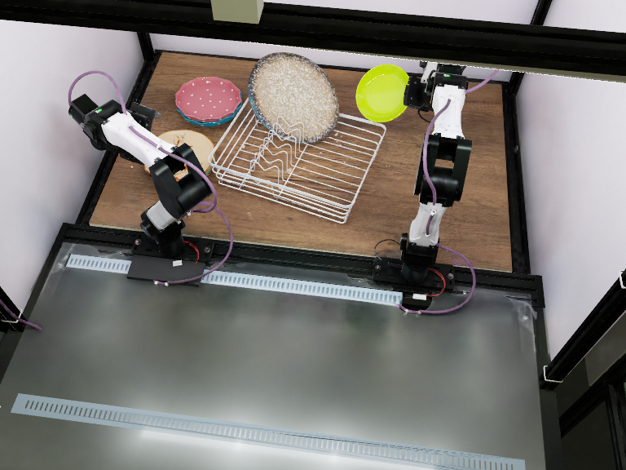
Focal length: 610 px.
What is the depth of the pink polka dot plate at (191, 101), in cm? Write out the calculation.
Physical span: about 19.3 cm
Opposite edges: (176, 99), (241, 99)
Span in the image = 241 - 176 = 65 px
Distance from the camera = focal length * physical span / span in the image = 610 * 19.3 / 65 = 181.1 cm
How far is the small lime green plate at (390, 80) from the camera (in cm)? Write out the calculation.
Physical span: about 15.1 cm
Opposite edges: (382, 64), (382, 122)
Span in the image = 122 - 64 = 58 px
Distance from the camera = focal length * physical span / span in the image = 610 * 15.1 / 58 = 158.8 cm
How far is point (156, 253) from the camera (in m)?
1.537
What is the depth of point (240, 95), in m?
1.859
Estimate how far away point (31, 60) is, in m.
1.378
